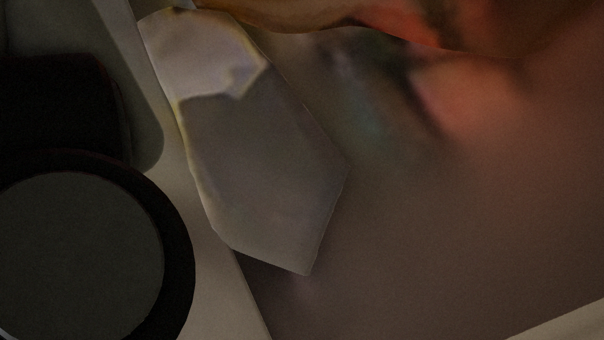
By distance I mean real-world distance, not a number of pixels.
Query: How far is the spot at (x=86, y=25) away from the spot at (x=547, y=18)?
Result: about 27.4 centimetres
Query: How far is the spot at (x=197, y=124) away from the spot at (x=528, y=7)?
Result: about 18.3 centimetres
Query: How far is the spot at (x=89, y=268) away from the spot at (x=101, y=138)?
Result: about 5.8 centimetres
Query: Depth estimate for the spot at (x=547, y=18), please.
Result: about 47.8 centimetres
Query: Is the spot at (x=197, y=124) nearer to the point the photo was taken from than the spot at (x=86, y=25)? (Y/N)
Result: N
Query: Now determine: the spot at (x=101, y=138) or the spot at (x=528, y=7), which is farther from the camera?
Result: the spot at (x=528, y=7)
